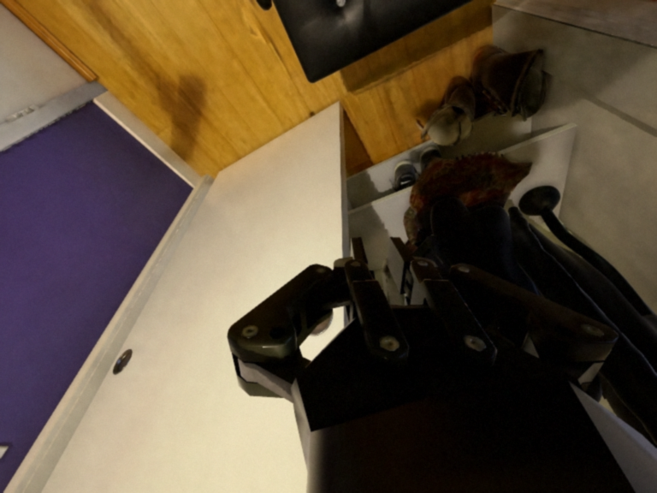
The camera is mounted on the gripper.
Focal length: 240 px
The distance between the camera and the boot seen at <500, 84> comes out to 73.3 centimetres.
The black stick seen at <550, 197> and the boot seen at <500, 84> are 37.4 centimetres apart.
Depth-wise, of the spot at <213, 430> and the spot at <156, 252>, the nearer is the spot at <213, 430>.
